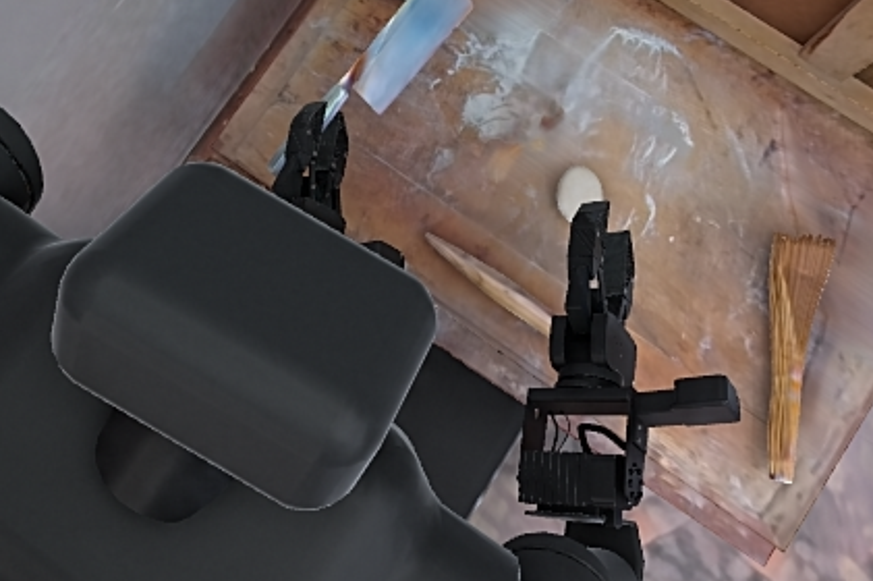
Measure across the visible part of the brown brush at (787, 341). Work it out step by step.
Real size ≈ 28.3 cm
Edge pixels: (767, 466), (805, 234)
Apparent size = √((805 - 767)² + (466 - 234)²) = 235 px
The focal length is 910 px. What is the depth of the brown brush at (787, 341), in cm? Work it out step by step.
Distance from the camera = focal length × real size / apparent size = 910 × 28.3 / 235 = 109.6 cm
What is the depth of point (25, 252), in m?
0.499
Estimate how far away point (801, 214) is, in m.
1.165
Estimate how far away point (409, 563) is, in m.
0.461
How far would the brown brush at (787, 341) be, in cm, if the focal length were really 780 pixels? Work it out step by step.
Distance from the camera = focal length × real size / apparent size = 780 × 28.3 / 235 = 93.9 cm
